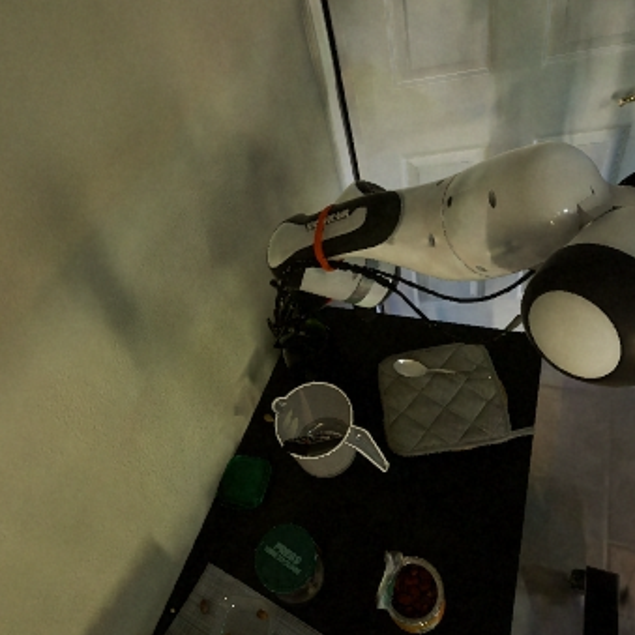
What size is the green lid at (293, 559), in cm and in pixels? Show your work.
Physical span: about 8.7 cm
Edges: (254, 559), (316, 559)
Apparent span = 316 - 254 = 62 px
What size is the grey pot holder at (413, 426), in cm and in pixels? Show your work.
Physical span: about 21.0 cm
Edges: (382, 408), (500, 389)
Apparent span = sqrt((500 - 382)^2 + (408 - 389)^2) = 120 px
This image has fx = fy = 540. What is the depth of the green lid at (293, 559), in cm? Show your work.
Distance from the camera = focal length * physical span / apparent span = 540 * 8.7 / 62 = 75.8 cm
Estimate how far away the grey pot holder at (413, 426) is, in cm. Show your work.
Distance from the camera = focal length * physical span / apparent span = 540 * 21.0 / 120 = 94.5 cm
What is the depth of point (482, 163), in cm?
48.0
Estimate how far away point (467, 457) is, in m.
0.896
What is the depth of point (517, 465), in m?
0.872
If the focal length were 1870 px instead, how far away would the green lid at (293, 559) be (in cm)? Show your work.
Distance from the camera = focal length * physical span / apparent span = 1870 * 8.7 / 62 = 262.4 cm
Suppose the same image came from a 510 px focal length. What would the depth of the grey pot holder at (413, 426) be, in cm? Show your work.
Distance from the camera = focal length * physical span / apparent span = 510 * 21.0 / 120 = 89.2 cm
